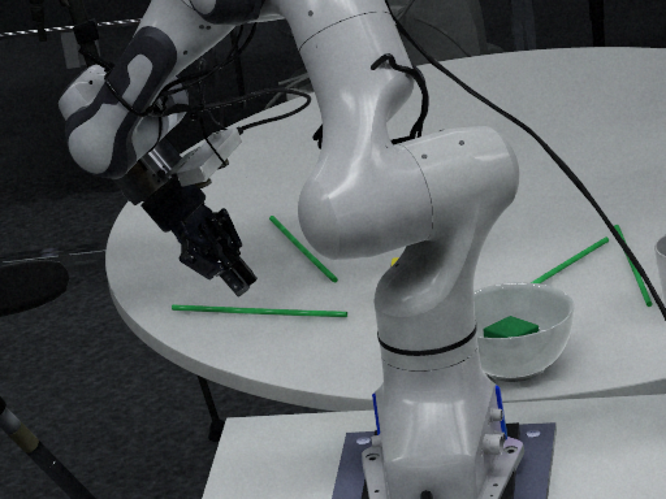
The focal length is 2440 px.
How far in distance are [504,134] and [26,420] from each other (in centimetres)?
135.2

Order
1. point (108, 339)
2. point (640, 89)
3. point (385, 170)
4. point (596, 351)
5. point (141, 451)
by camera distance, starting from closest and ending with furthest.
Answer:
point (385, 170), point (596, 351), point (640, 89), point (141, 451), point (108, 339)

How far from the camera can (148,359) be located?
481.4 cm

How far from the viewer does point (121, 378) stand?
4.752 m

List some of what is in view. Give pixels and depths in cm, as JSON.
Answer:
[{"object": "green straw", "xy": [306, 252], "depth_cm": 339.2}]

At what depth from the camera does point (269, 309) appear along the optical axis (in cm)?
324.1

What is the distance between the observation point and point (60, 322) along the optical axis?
16.452 ft

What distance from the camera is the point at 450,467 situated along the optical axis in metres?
2.674

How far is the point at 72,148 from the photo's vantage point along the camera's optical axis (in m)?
3.061

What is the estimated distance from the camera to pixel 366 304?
127.45 inches

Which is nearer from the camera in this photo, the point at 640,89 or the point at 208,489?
the point at 208,489

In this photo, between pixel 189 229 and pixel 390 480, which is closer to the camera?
pixel 390 480

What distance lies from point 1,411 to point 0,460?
63.19 inches

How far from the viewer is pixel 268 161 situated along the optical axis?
3730 mm

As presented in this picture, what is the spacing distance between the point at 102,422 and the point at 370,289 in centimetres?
143.0

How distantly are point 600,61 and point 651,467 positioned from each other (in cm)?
129.6

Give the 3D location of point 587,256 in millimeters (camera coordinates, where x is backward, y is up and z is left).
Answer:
(-3288, -10, -343)

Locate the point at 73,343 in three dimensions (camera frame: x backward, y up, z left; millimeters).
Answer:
(-4919, -190, 524)
